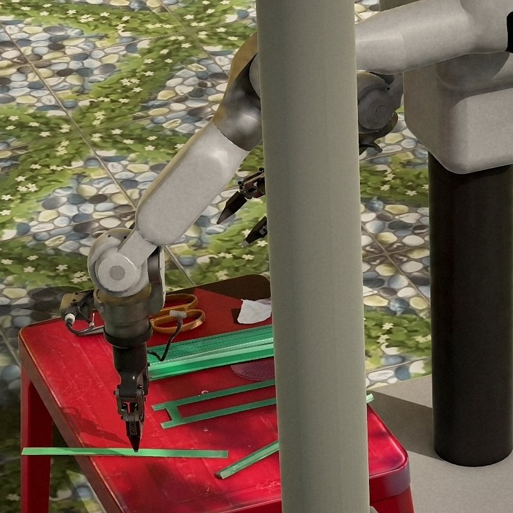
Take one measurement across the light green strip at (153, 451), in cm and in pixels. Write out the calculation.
True size ~ 30.4 cm
Edges: (22, 450), (227, 453)
Size in pixels = sqrt((227 - 22)**2 + (453 - 450)**2) = 205 px
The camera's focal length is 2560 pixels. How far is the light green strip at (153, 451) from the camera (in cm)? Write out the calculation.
Depth = focal length * true size / size in pixels = 2560 * 30.4 / 205 = 379.6 cm
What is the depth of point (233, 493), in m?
3.644
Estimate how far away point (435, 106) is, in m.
3.736
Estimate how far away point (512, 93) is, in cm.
371.5
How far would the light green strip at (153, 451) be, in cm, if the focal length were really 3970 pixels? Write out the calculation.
Depth = focal length * true size / size in pixels = 3970 * 30.4 / 205 = 588.7 cm
